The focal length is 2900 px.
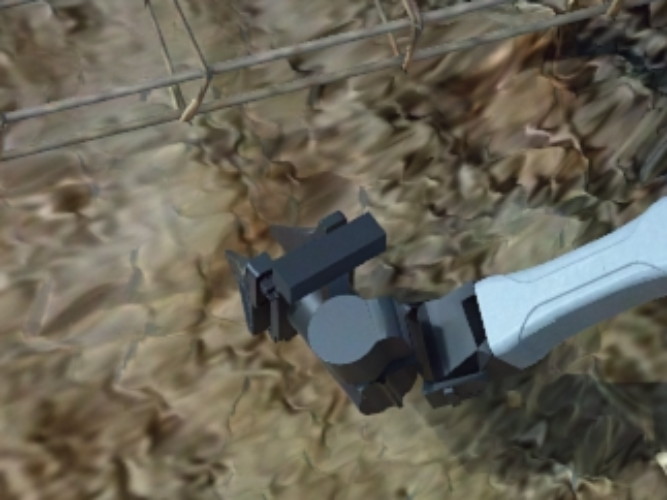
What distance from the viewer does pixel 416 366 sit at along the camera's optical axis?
2255 mm

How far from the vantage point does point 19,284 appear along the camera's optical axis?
7.949 feet

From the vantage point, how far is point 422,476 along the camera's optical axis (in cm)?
239.5

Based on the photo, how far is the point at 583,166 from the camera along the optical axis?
2.51 meters

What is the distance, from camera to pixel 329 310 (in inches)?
87.52

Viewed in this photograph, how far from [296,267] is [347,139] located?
0.33m

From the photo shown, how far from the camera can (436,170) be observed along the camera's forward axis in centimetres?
252.4

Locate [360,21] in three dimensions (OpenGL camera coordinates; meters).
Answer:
(0.024, 0.202, -2.567)

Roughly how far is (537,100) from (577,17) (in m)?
0.19

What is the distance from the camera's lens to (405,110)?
254.6 cm

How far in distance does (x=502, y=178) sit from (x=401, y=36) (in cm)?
16.3

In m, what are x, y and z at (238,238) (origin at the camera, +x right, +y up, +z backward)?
(-0.081, 0.010, -2.467)

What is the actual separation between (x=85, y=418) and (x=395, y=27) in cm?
42.4

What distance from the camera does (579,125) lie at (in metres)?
2.53

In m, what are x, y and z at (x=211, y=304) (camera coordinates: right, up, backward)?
(-0.103, -0.046, -2.458)

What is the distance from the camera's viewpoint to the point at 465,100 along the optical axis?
100.39 inches

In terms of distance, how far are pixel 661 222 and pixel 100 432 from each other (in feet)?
1.68
